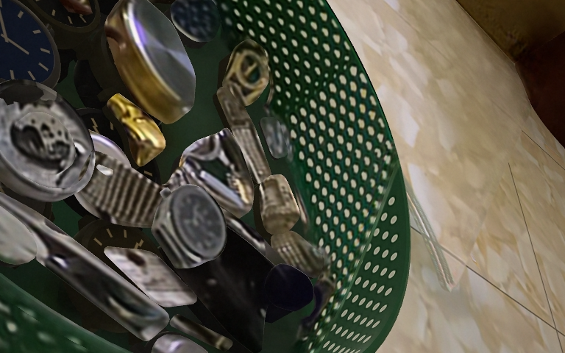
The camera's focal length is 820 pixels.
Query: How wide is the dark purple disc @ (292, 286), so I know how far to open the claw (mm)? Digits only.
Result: 16
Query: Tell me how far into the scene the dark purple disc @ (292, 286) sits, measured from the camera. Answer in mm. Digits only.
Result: 288
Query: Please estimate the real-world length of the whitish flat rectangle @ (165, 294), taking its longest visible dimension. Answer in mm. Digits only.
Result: 25
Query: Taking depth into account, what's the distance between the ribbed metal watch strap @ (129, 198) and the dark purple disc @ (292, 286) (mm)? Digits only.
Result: 72
